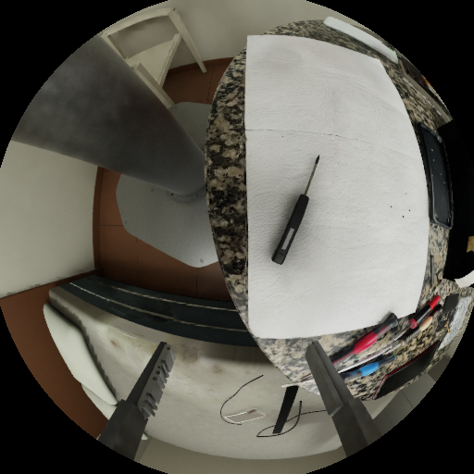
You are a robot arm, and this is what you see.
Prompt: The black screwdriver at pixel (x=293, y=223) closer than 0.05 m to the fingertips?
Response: no

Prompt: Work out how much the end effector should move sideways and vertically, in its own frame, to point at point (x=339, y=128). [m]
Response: 0.096 right, then 0.161 up

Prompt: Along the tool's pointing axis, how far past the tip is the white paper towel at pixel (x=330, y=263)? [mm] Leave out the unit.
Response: 57

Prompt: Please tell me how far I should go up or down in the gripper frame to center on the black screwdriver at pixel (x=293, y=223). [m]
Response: 0.068 up

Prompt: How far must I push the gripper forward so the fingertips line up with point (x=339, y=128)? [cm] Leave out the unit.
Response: 6.9

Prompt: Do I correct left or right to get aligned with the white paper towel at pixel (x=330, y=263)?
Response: right

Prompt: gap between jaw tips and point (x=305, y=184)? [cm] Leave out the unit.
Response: 13.2

